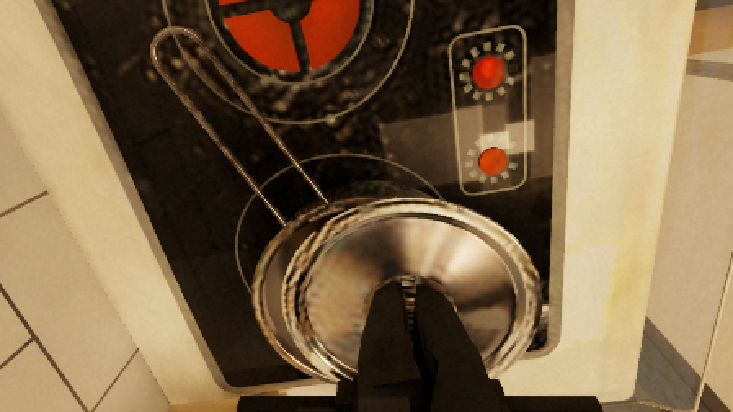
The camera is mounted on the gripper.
1. From the wrist camera view, is the silver pot @ (x=299, y=224) on the gripper's left side?
yes
2. From what the wrist cam shows, up or down to be dead-on the silver pot @ (x=299, y=224)?
up
